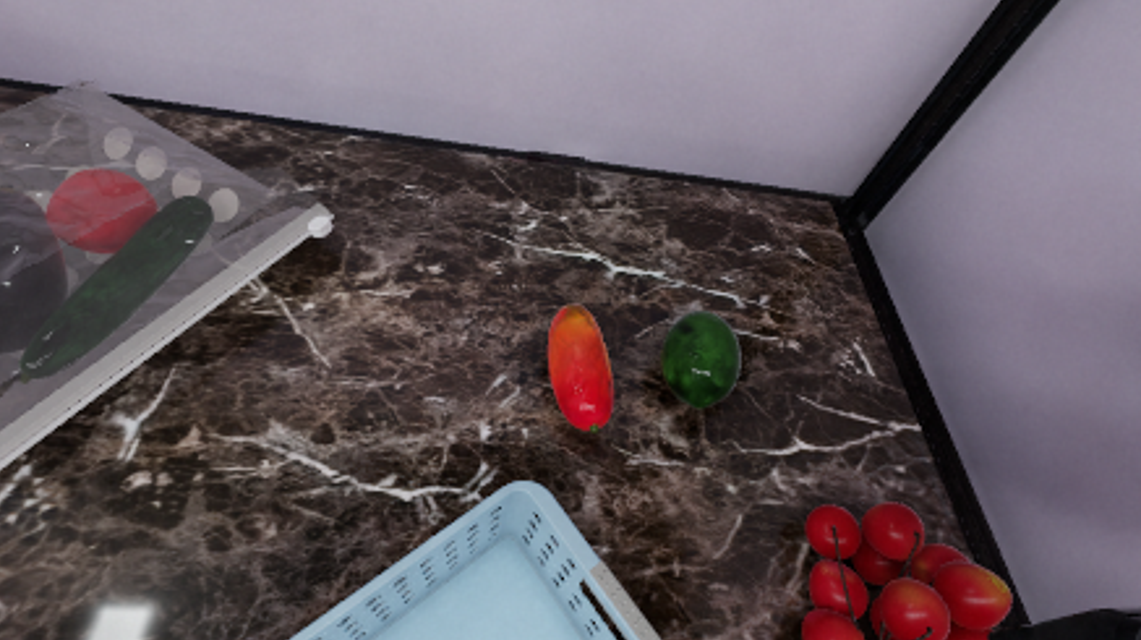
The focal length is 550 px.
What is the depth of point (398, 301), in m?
0.477
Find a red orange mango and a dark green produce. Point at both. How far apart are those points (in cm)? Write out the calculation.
Red orange mango: pixel (573, 327), depth ≈ 44.0 cm
Dark green produce: pixel (706, 346), depth ≈ 43.0 cm
Offset in the image plane ≈ 10.6 cm
Depth offset = 44.0 - 43.0 = 1.0 cm
Straight-line distance = √(offset in the image plane² + depth offset²) = √(10.6² + 1.0²) = 10.6 cm
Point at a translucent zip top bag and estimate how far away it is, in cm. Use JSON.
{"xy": [71, 158], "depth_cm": 41.2}
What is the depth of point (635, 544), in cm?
39.3
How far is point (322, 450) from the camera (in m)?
0.392
